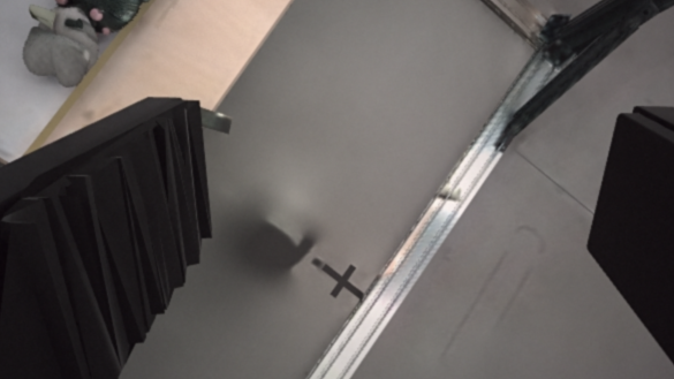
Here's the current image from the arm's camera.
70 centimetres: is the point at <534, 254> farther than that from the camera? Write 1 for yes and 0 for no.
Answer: 1
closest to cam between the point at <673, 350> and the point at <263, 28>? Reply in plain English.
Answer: I'd say the point at <673, 350>.
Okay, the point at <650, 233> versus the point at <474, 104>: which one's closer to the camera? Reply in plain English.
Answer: The point at <650, 233> is the nearer one.
